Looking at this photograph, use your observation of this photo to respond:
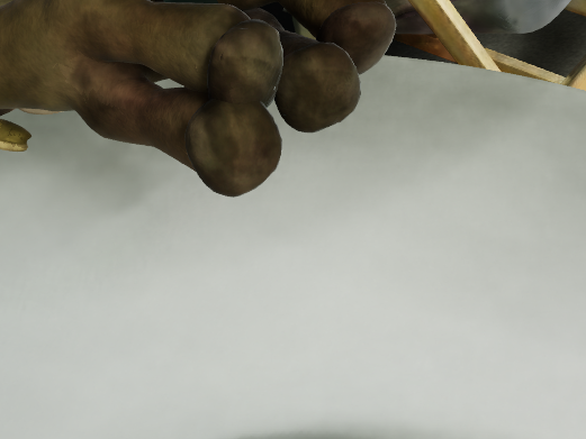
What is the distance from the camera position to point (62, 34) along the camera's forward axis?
1.129 ft

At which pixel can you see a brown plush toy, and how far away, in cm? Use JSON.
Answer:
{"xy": [39, 14], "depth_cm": 35.0}

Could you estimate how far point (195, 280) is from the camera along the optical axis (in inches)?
14.87

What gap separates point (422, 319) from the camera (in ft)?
1.08

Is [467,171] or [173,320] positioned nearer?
[173,320]

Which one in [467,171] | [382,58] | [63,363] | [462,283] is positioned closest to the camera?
[462,283]

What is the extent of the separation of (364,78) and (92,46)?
15.8 centimetres

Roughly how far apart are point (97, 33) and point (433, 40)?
1.84 meters

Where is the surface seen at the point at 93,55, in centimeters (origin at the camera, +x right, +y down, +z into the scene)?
(-7.0, -5.8, 34.7)

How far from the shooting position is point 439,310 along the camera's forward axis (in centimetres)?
33.1

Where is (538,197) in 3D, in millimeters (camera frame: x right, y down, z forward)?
(89, -8, 363)

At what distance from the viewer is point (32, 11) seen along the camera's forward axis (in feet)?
1.16

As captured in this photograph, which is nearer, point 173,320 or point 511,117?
point 173,320

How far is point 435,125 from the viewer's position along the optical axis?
416 millimetres

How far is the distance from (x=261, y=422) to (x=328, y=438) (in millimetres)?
24

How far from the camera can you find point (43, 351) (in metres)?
0.37

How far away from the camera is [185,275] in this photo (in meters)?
0.38

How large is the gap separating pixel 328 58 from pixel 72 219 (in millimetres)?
160
